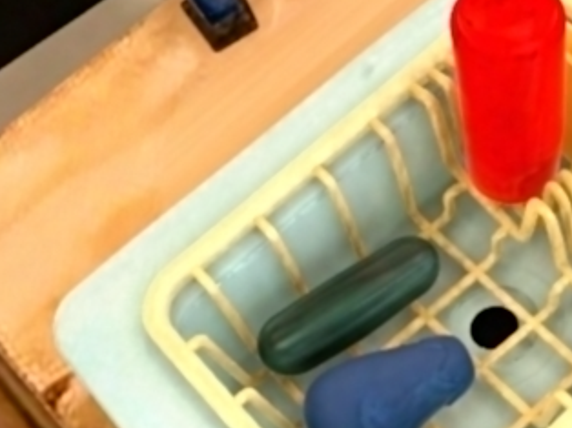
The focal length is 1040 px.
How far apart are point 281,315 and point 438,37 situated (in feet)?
0.36

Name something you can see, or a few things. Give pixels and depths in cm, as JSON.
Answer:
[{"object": "dark green cucumber", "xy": [368, 303], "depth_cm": 35.0}, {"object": "clamp", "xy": [214, 6], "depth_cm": 48.2}, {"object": "red squeeze bottle", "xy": [500, 73], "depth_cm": 29.4}]

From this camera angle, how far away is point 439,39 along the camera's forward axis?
35.4cm

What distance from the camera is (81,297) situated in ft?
1.14

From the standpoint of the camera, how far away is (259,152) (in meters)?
0.36

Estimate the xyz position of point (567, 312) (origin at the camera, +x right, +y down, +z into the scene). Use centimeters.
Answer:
(10.0, 3.5, 36.2)

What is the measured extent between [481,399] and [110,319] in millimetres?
128

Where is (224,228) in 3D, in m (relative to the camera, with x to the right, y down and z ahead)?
(-0.019, 0.005, 0.338)

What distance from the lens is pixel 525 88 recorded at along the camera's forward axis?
30.0 centimetres

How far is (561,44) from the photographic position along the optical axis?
0.29 meters

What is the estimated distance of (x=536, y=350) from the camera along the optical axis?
0.36m

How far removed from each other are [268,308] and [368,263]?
0.132ft

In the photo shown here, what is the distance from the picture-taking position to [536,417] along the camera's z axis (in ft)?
1.11

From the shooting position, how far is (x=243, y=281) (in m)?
0.35

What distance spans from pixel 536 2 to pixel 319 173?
9.3cm

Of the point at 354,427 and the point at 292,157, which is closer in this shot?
the point at 354,427

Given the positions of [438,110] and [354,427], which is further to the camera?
[438,110]
